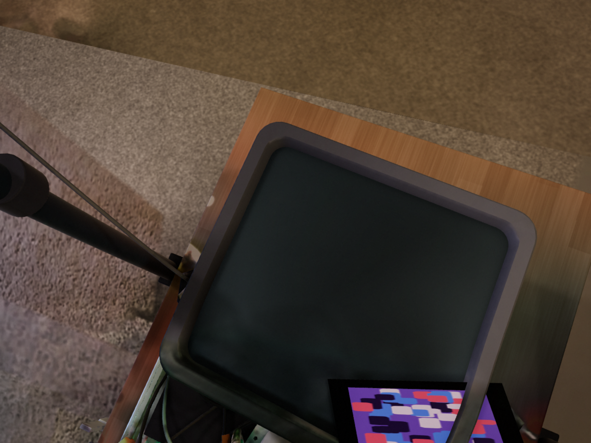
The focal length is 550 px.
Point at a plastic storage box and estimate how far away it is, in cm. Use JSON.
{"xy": [322, 290], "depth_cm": 62.7}
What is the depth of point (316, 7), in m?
1.825
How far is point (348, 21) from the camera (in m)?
1.799
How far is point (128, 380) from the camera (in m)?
0.868
